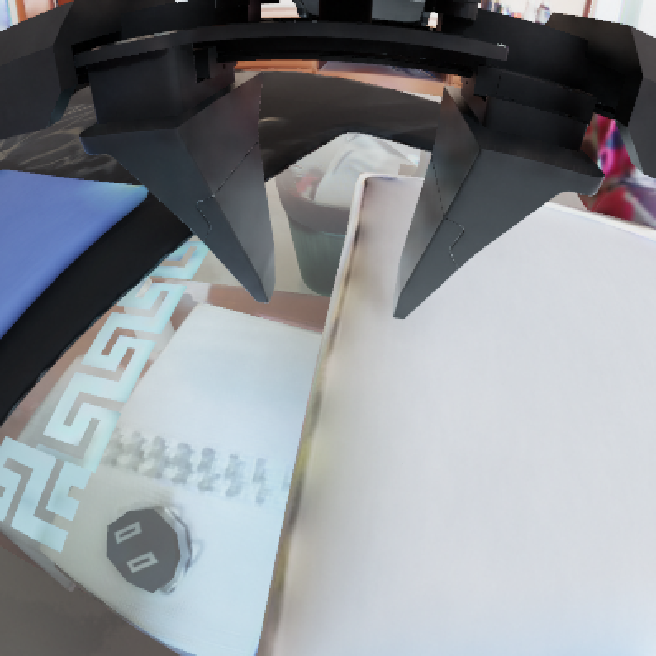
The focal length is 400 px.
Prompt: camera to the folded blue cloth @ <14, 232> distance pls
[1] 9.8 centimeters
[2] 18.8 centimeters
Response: 2

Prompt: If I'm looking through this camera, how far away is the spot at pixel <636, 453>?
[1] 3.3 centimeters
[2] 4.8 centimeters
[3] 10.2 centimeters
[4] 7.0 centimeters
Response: 3

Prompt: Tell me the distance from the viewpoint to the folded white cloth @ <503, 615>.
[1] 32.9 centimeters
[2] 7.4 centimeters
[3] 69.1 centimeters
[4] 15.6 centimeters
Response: 2

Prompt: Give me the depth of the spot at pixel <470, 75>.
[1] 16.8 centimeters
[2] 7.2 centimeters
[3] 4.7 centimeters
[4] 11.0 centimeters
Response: 2

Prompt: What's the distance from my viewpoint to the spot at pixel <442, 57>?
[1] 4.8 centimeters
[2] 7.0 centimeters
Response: 2

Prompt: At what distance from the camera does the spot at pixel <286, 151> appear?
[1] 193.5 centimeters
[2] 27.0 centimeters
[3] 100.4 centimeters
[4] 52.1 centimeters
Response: 2

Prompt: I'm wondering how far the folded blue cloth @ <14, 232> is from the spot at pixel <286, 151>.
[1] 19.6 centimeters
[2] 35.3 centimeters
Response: 1

